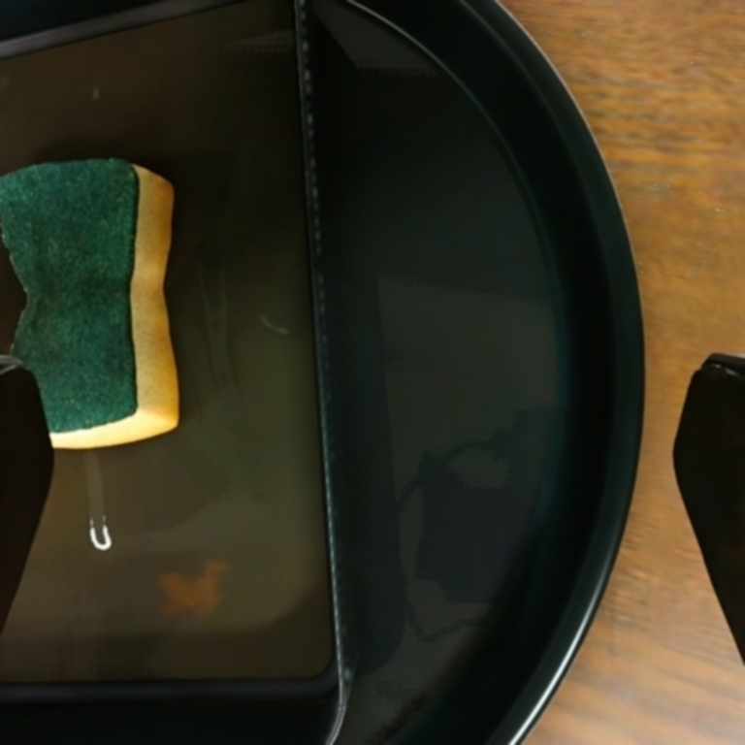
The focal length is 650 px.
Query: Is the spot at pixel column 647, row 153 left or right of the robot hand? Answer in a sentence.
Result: From the hand's current position, the spot at pixel column 647, row 153 is to the right.
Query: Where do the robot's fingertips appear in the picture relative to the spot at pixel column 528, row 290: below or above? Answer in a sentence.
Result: In the picture, the robot's fingertips are below the spot at pixel column 528, row 290.
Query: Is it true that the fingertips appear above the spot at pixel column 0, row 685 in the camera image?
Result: Yes.
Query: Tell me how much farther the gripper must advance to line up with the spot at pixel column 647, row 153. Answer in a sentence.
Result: The along-axis distance from the fingertips to the spot at pixel column 647, row 153 works out to 160 mm.
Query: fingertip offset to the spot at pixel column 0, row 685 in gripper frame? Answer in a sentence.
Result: Getting the fingertips onto the spot at pixel column 0, row 685 requires moving 126 mm left, 161 mm down and 84 mm forward.
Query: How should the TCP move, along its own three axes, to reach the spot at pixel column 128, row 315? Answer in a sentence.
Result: The fingertips will meet the spot at pixel column 128, row 315 after a gripper-frame move of 79 mm left, 47 mm down and 135 mm forward.
